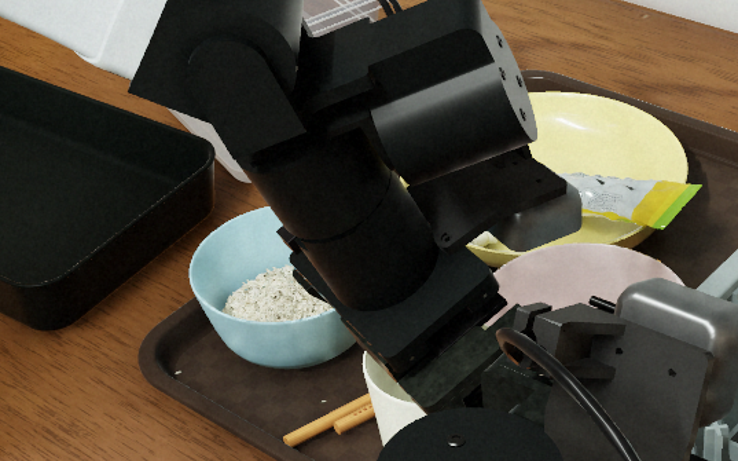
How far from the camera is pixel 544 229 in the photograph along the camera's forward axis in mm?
803

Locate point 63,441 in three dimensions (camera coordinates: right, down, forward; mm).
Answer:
(-183, 127, 974)

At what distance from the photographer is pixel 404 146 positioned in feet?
2.33

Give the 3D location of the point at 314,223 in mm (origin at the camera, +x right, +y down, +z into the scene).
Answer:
(-25, -3, 738)

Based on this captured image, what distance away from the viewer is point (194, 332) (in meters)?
1.03

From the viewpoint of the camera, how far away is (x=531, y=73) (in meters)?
1.21

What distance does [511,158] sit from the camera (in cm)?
81.9

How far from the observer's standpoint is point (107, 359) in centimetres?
103.0

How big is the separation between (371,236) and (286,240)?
0.05 m

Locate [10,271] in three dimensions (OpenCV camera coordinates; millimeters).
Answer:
(-247, 29, 1110)

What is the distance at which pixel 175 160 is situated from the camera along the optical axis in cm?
116.3

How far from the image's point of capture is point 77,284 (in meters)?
1.04

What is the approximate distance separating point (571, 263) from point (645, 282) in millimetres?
418

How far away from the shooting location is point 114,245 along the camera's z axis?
1.06 m
